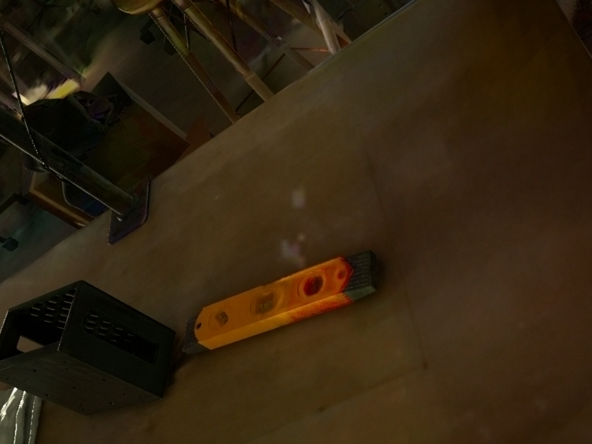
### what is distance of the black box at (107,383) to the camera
Looks like 705mm.

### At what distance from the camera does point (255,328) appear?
Close to 677mm.

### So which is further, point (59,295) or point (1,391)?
Probably point (1,391).

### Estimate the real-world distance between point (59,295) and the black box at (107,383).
Roughly 104mm in a straight line.

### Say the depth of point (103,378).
Around 693mm.

